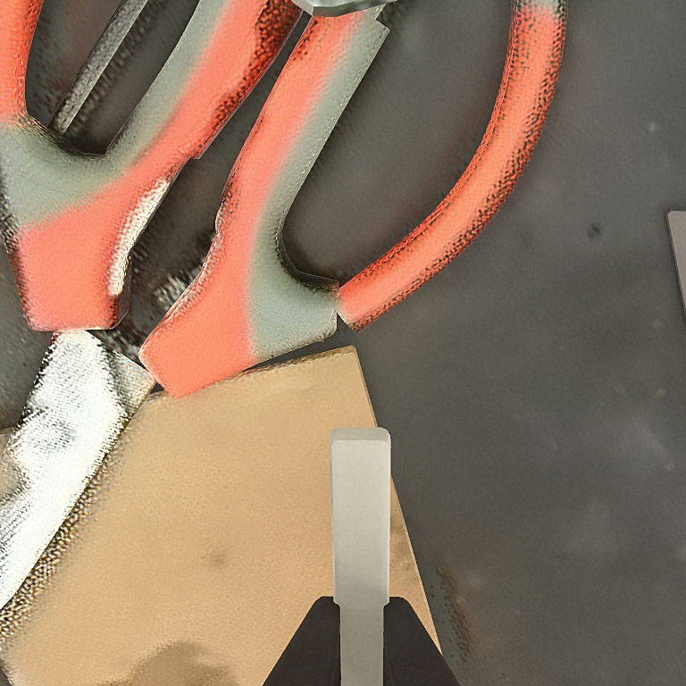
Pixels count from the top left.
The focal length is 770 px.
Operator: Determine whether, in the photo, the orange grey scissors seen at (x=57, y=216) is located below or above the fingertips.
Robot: above
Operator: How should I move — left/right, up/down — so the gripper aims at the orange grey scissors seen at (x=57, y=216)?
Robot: 53 millimeters to the left; 46 millimeters up
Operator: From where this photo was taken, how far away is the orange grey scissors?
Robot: 134 millimeters
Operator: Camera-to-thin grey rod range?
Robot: 130 millimeters
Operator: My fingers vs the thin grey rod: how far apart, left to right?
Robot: 48 millimeters to the left
